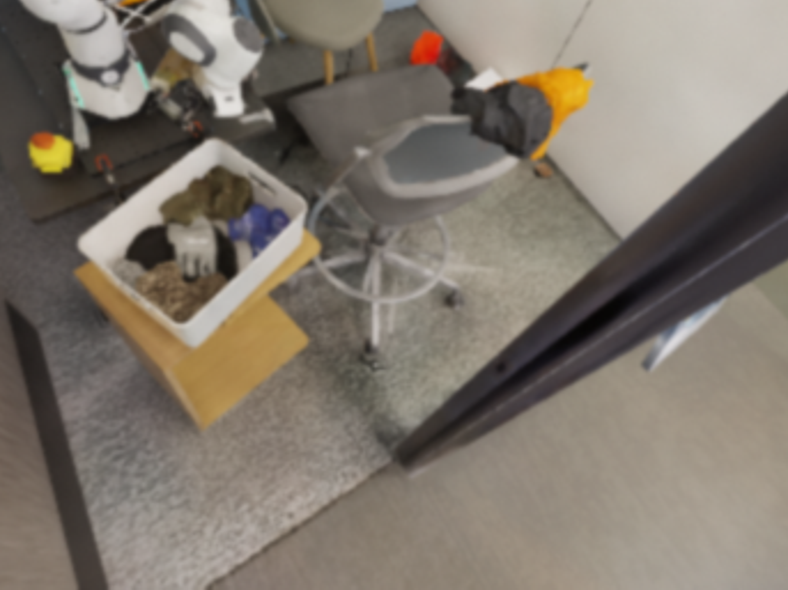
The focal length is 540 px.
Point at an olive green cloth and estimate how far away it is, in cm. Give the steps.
Location: (226, 196)
Edges: (165, 200), (252, 190)
Span in pixels = √((252 − 165)² + (200 − 190)²) = 88 px
Real span ≈ 19.4 cm
Depth = focal length × real span ÷ span in pixels = 540 × 19.4 ÷ 88 = 119.0 cm
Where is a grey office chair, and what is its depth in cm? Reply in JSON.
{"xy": [384, 175], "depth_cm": 119.5}
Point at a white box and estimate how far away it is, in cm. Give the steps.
Location: (113, 239)
Edges: (131, 300), (261, 169)
Span in pixels = √((261 − 131)² + (300 − 169)²) = 185 px
Real span ≈ 39.8 cm
Depth = focal length × real span ÷ span in pixels = 540 × 39.8 ÷ 185 = 116.2 cm
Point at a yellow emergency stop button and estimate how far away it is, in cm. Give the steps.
Location: (47, 148)
Edges: (53, 135), (53, 179)
Span in pixels = 179 − 135 = 44 px
Real span ≈ 10.1 cm
Depth = focal length × real span ÷ span in pixels = 540 × 10.1 ÷ 44 = 124.0 cm
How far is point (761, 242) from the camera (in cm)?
48.8
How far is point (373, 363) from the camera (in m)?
1.929
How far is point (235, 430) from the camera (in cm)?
173.0
